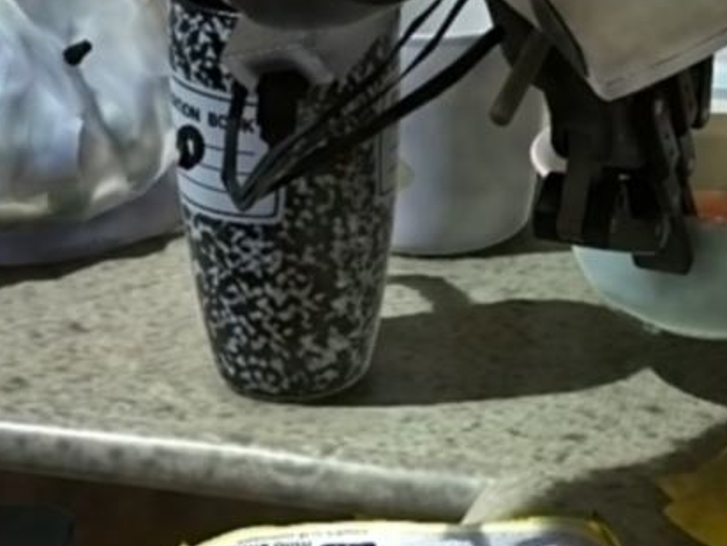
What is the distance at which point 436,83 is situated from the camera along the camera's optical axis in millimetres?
1003

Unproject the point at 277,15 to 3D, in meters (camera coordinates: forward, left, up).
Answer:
(0.920, 0.025, 0.074)

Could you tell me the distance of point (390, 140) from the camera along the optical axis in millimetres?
1193

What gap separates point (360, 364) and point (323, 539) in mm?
197

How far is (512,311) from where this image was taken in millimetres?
1302

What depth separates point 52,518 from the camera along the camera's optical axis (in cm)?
115.3

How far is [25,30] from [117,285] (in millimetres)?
112

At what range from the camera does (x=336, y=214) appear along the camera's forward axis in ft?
3.88

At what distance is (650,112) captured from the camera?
3.536ft

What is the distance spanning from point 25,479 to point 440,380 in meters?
0.17

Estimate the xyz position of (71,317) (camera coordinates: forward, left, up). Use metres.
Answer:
(1.306, 0.119, -0.018)

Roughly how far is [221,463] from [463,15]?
302 mm

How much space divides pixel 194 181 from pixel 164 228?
0.642 feet

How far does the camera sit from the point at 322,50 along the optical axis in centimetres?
102.3

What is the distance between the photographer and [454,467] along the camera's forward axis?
1169 mm

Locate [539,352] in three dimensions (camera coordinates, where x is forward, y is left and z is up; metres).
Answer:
(1.263, -0.069, -0.031)

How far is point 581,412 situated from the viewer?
120.9cm
